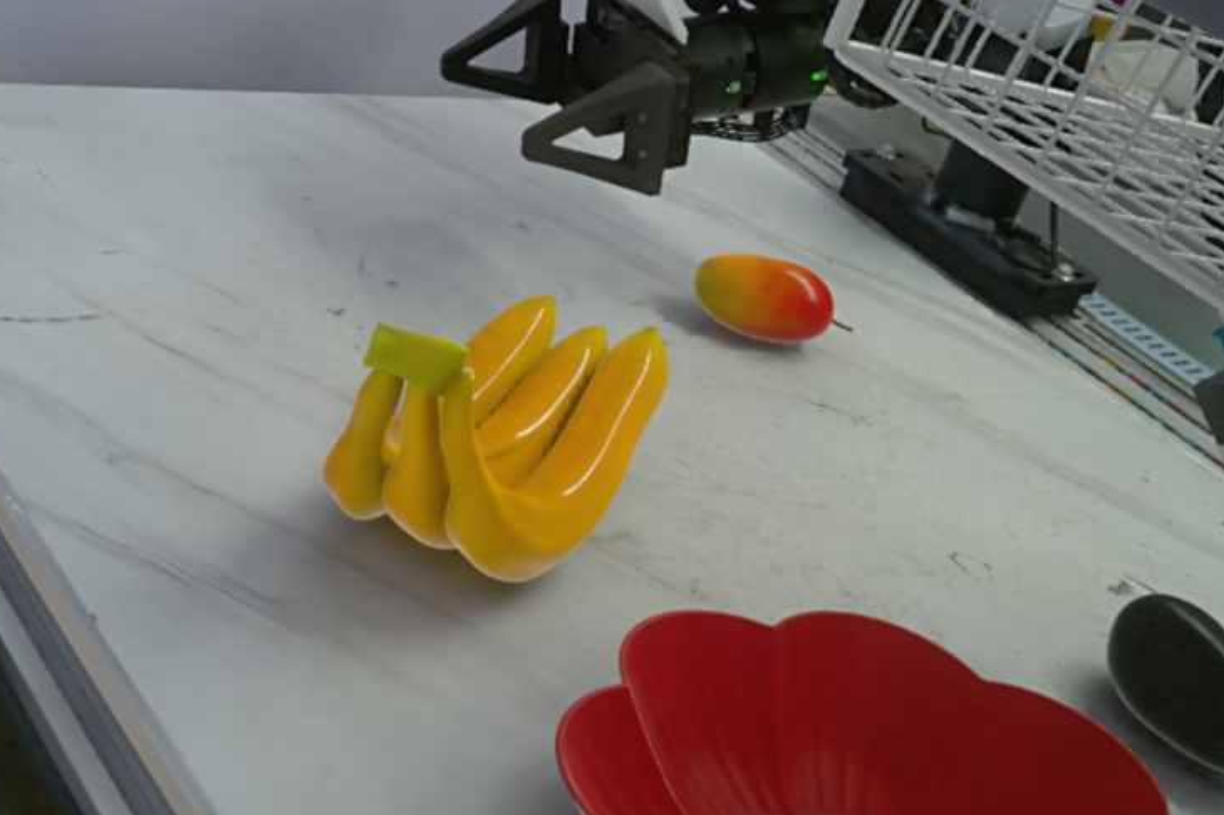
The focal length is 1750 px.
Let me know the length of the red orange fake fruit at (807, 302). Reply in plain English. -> Maybe 3.2 inches.
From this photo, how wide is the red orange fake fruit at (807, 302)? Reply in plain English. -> Somewhere near 1.8 inches.
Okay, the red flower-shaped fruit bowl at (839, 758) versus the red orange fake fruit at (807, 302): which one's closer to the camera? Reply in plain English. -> The red flower-shaped fruit bowl is the nearer one.
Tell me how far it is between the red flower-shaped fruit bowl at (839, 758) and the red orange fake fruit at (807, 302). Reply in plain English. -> I'd say 15.0 inches.
